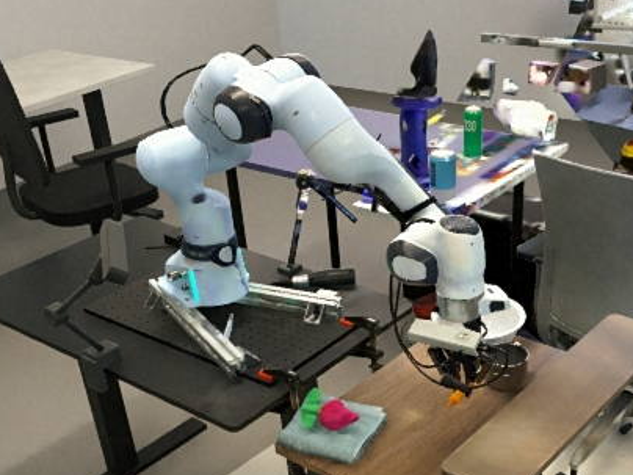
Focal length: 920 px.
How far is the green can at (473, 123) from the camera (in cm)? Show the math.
True size ≈ 15.8 cm
Endpoints: (473, 105), (473, 156)
Size in pixels = 156 − 105 = 51 px
Distance from the camera = focal length × true size ÷ size in pixels = 920 × 15.8 ÷ 51 = 285.0 cm
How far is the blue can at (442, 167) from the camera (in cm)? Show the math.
True size ≈ 14.3 cm
Endpoints: (442, 148), (442, 200)
Size in pixels = 200 − 148 = 52 px
Distance from the camera = focal length × true size ÷ size in pixels = 920 × 14.3 ÷ 52 = 253.0 cm
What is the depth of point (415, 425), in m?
1.830
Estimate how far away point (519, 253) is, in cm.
264.3
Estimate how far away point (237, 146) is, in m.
1.905
